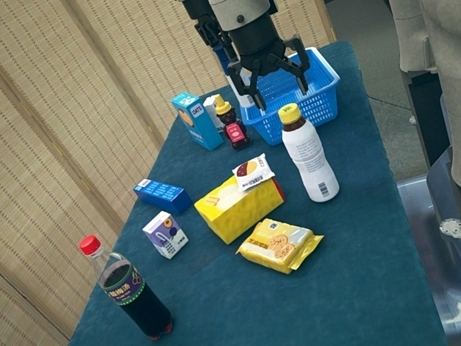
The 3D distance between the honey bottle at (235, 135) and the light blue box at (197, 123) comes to 13.2 centimetres.
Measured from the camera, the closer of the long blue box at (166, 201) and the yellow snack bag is the yellow snack bag.
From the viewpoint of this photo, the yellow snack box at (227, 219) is 89.7 centimetres away.
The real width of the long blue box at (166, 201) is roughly 7.0 centimetres.
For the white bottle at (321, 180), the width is 6.0 centimetres.
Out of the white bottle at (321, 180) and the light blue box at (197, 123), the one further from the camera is the light blue box.
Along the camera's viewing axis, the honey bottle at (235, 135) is 121.9 centimetres out.
